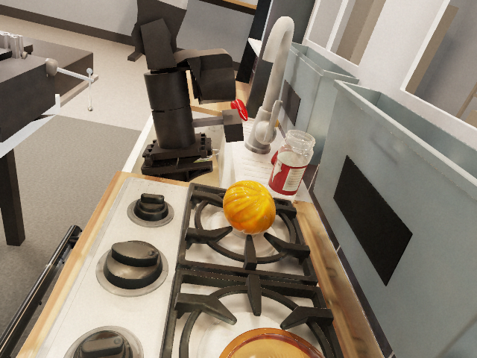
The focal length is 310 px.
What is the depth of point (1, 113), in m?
0.345
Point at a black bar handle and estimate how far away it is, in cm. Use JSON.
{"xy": [13, 333], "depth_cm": 24.6}
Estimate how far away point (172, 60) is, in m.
0.381
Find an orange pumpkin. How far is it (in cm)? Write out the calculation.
Pixel: (250, 204)
Endpoints: (249, 180), (249, 234)
Apparent size = 234 - 180 = 54 px
True size ~ 5.5 cm
Distance = focal length * true size / apparent size = 310 * 5.5 / 54 = 31.6 cm
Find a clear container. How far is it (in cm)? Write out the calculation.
Pixel: (293, 167)
Endpoints: (275, 160), (305, 170)
Apparent size = sqrt((305 - 275)**2 + (170 - 160)**2) = 32 px
True size ~ 4.1 cm
Distance = focal length * true size / apparent size = 310 * 4.1 / 32 = 39.7 cm
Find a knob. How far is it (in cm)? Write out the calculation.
Pixel: (153, 212)
Endpoints: (133, 207), (167, 207)
Apparent size = 167 - 133 = 34 px
True size ~ 3.4 cm
Distance = focal length * true size / apparent size = 310 * 3.4 / 34 = 31.0 cm
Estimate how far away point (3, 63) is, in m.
0.385
